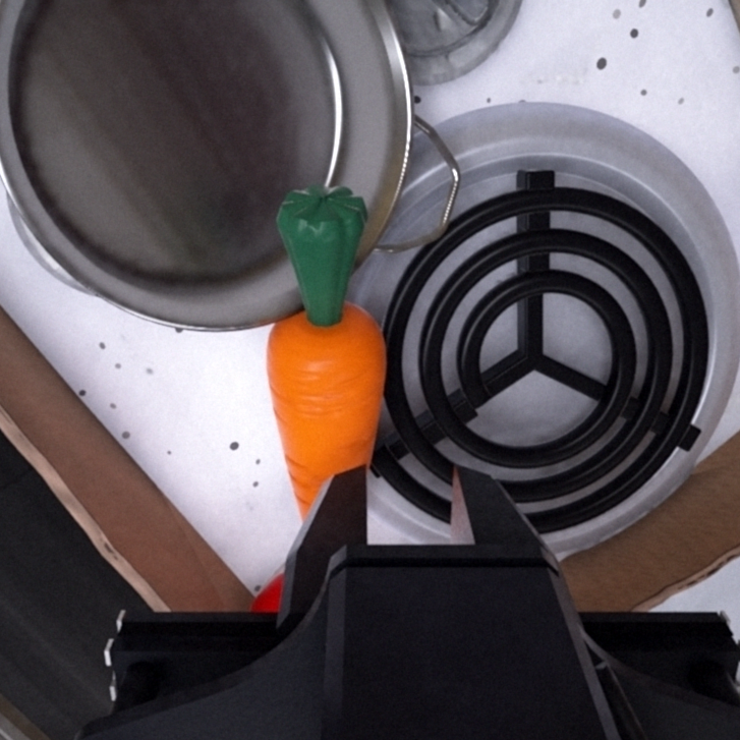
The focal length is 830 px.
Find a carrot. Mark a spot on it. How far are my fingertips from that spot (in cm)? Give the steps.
Where the fingertips would meet: pixel (409, 513), depth ≈ 17.8 cm
Carrot: pixel (326, 237), depth ≈ 16.9 cm
Ahead = object depth − fingertip depth = 16.9 − 17.8 = -0.9 cm
Right of the fingertips ≈ -1.7 cm
Down from the fingertips ≈ -5.8 cm
Distance = √(ahead² + right² + down²) = √((-0.9)² + (-1.7)² + (-5.8)²) = 6.1 cm
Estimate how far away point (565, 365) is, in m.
0.236
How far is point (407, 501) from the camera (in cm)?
23.8
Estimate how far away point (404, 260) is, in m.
0.228
